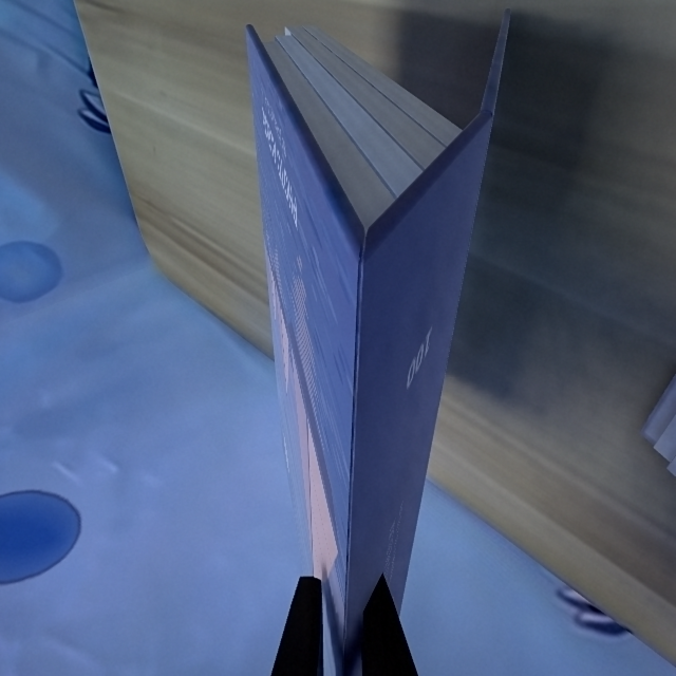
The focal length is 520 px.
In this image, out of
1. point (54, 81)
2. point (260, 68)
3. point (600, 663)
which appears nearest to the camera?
point (260, 68)

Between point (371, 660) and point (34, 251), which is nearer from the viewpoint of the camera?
point (371, 660)

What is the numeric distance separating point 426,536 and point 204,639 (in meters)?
0.141

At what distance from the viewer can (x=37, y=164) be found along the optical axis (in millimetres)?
439

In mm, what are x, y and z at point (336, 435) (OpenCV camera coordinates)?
(0, 13, 69)

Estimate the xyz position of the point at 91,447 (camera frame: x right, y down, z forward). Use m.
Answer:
(-0.167, 0.074, 0.352)

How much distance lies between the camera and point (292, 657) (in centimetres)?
9.3

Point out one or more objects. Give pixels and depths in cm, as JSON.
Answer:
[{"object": "purple blue photo album", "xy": [369, 263], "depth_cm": 4.5}]

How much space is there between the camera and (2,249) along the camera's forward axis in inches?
17.55

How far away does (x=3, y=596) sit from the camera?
0.915ft

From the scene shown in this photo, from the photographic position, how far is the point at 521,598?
0.300 metres

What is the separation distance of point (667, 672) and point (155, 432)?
1.099ft

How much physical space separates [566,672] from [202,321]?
38.1cm

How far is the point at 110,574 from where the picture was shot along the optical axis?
0.943 feet

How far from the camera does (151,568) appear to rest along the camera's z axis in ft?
0.954

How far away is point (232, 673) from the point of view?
25.6 cm

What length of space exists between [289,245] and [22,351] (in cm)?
41.7

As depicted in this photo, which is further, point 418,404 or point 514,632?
point 514,632
